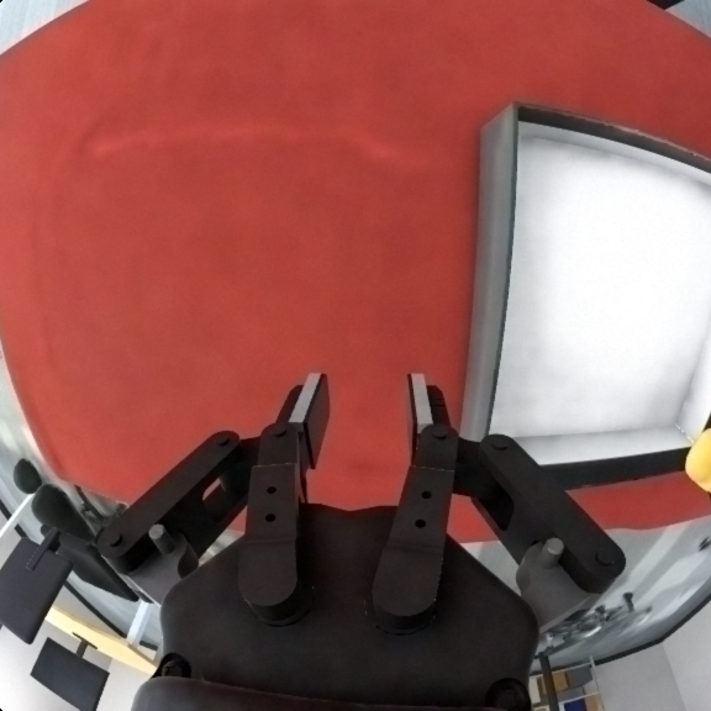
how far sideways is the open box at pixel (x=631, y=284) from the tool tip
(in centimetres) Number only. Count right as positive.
20.3
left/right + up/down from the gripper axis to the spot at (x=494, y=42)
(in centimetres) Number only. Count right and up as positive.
[8.0, 19.5]
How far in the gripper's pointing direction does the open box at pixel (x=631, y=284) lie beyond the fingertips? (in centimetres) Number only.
11.8
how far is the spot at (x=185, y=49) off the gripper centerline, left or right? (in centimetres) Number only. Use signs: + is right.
-14.2
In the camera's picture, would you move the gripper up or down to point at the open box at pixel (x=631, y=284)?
up
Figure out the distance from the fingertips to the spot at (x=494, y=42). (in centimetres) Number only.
24.5
